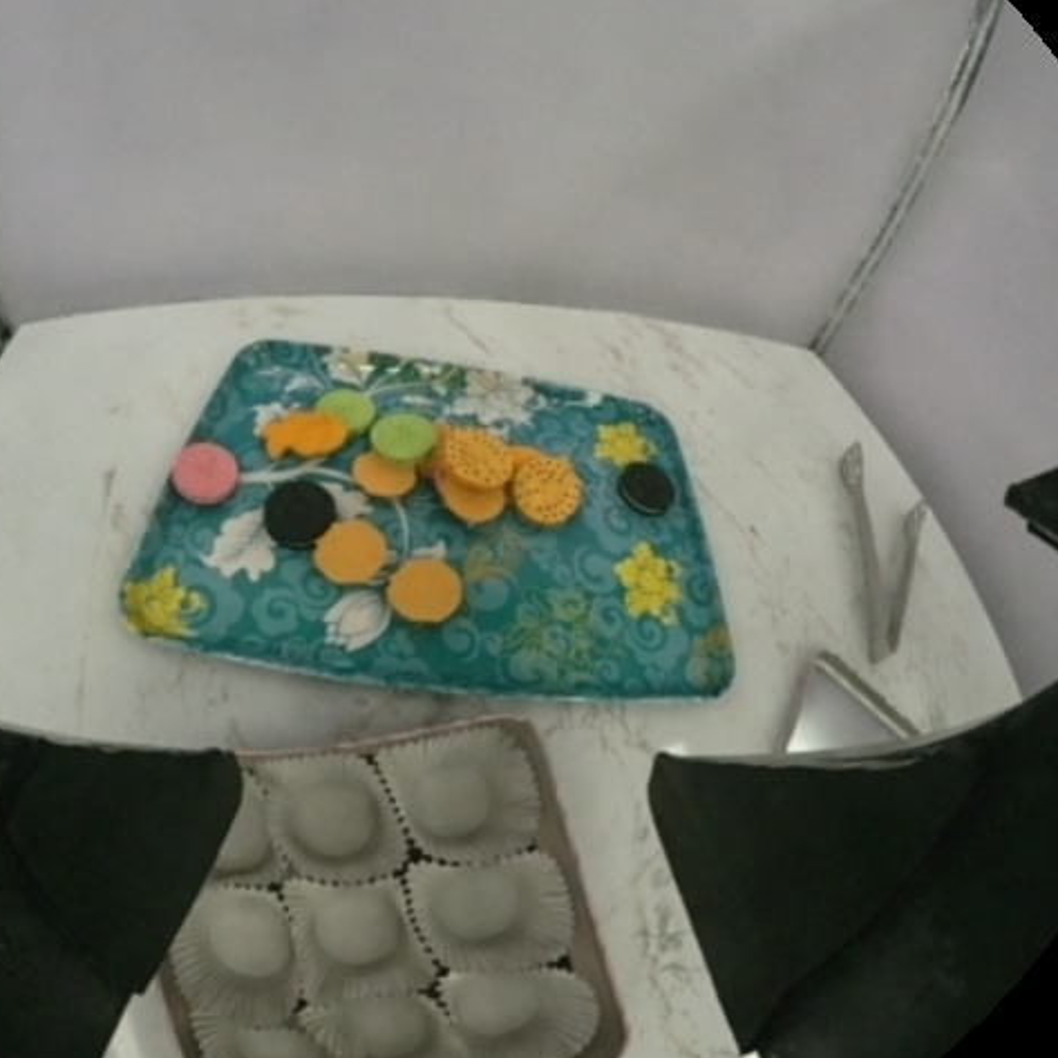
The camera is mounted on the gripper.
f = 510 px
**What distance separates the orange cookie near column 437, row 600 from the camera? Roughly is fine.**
28 cm

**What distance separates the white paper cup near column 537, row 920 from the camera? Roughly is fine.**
18 cm

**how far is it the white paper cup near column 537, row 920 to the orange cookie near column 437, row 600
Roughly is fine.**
18 cm

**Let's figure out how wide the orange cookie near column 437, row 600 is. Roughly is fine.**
4 cm

